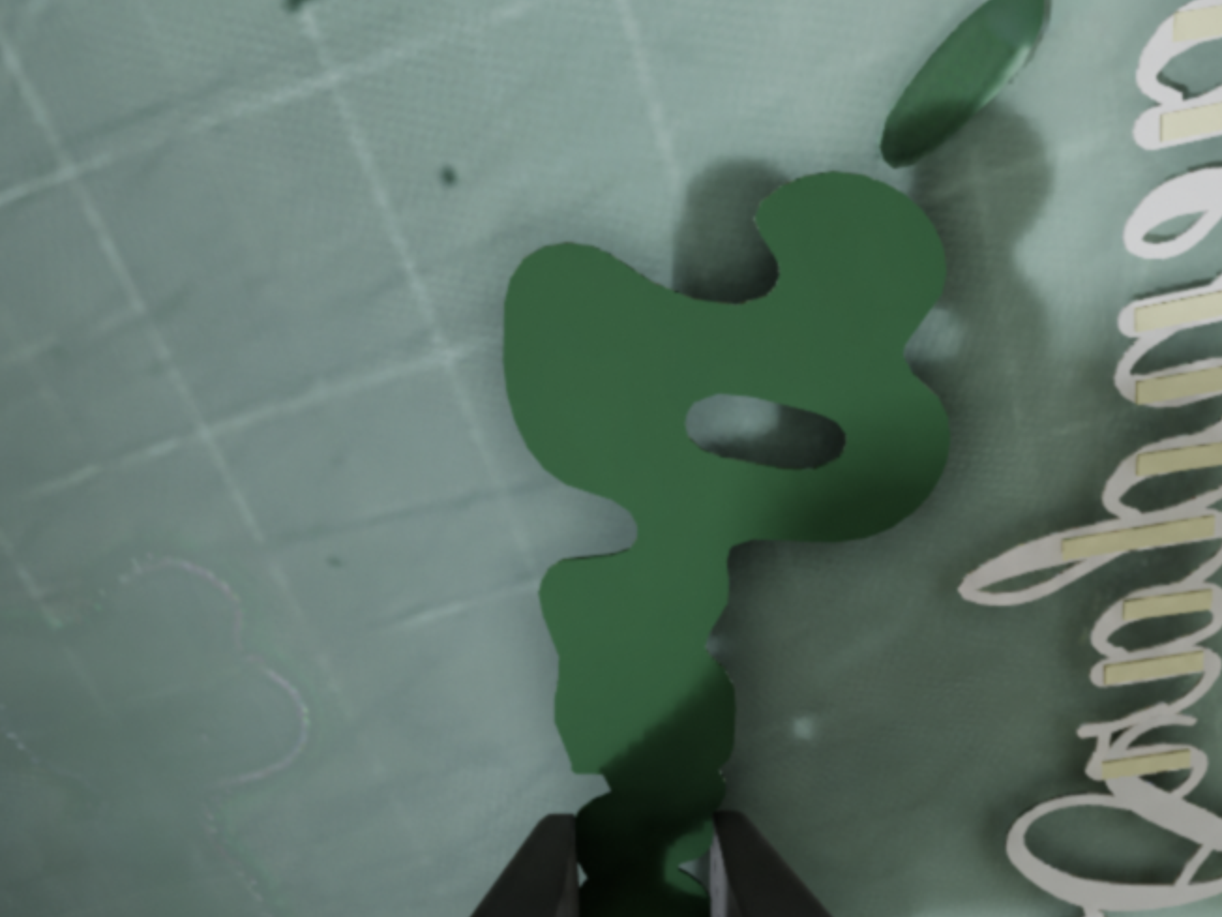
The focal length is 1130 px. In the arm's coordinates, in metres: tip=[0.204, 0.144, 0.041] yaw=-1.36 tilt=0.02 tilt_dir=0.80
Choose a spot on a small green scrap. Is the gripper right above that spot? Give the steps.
Small green scrap: pixel (953, 87)
Where the gripper would land: (641, 755)
Error right in the picture: about 0.027 m
Error up in the picture: about 0.069 m
Picture right, in the arm's axes = (cos(yaw), sin(yaw)) = (cos(-1.36), sin(-1.36)) = (0.209, -0.978)
Picture up, in the arm's axes = (-sin(yaw), cos(yaw)) = (0.978, 0.209)
Move = error right * picture right + error up * picture up = 0.027 * (0.209, -0.978) + 0.069 * (0.978, 0.209) = (0.073, -0.012) m
Target = tip + move = (0.204, 0.144) + (0.073, -0.012) = (0.277, 0.132) m
Distance to move = sqrt(0.073^2 + (-0.012)^2) = 0.074 m
Lined up (within 0.02 m)? 0.074 >= 0.02, so no
